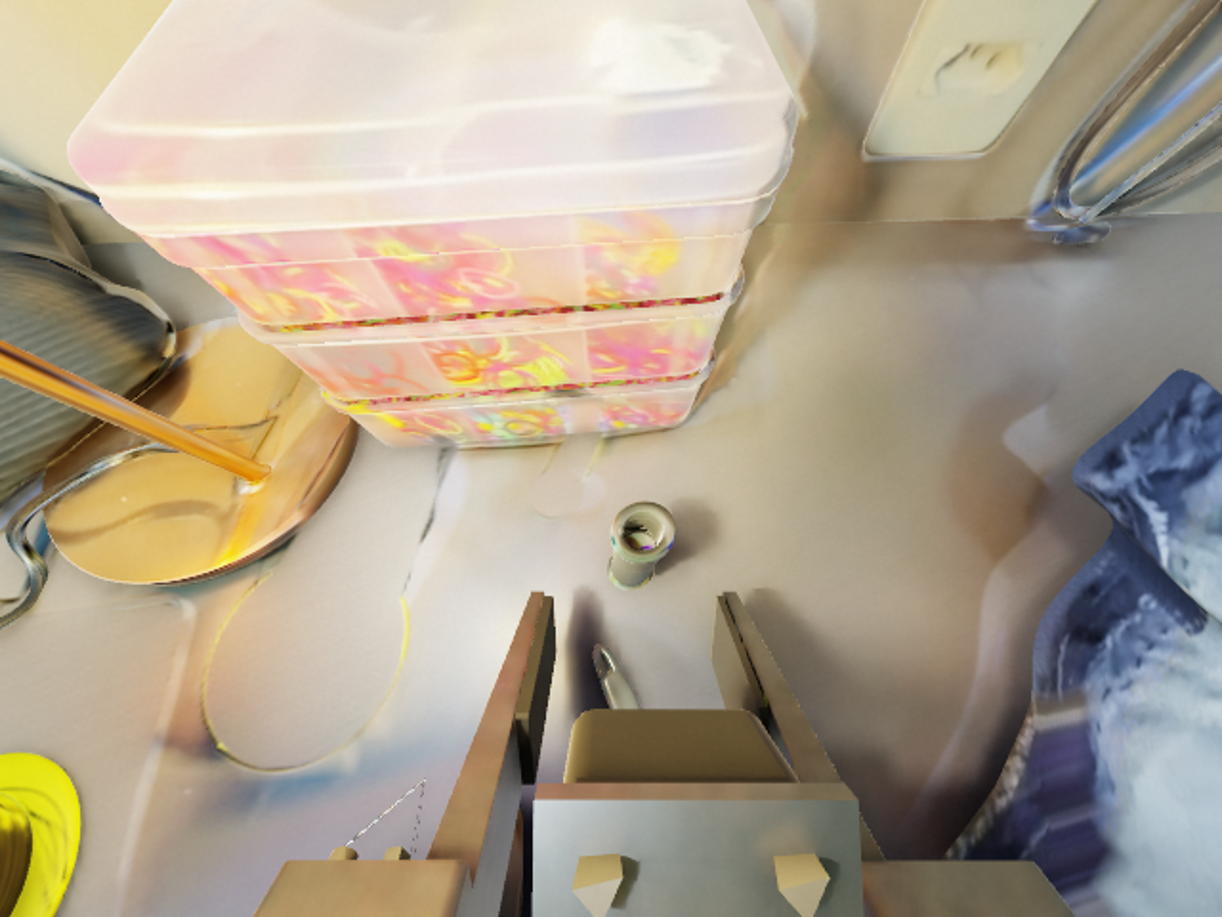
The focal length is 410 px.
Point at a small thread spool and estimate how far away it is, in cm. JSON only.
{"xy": [636, 547], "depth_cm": 14.6}
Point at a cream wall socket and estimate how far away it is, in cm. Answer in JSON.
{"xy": [980, 73], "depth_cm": 18.8}
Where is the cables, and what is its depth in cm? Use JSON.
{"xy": [1158, 60], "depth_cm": 18.1}
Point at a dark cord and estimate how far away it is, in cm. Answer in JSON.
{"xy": [12, 532], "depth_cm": 16.0}
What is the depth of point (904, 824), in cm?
13.9
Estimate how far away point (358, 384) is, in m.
0.149
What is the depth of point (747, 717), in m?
0.049
